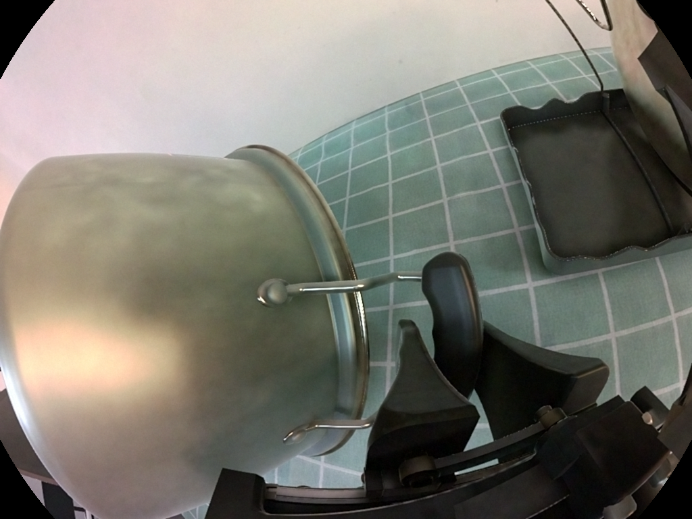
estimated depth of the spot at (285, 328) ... 8.8 cm
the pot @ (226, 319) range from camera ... 7.3 cm
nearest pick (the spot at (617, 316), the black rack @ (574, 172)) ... the spot at (617, 316)
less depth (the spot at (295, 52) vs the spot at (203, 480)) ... the spot at (203, 480)
